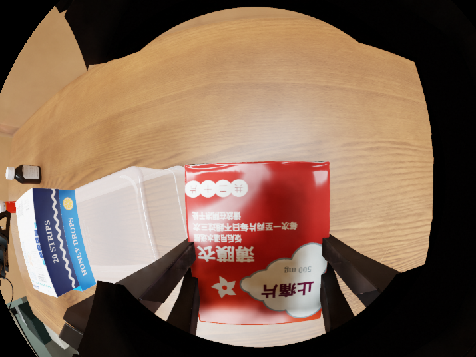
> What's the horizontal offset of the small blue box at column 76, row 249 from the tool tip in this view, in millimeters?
197 mm to the left, more or less.
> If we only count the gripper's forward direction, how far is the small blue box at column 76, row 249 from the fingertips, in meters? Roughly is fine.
0.01 m along the approach axis.
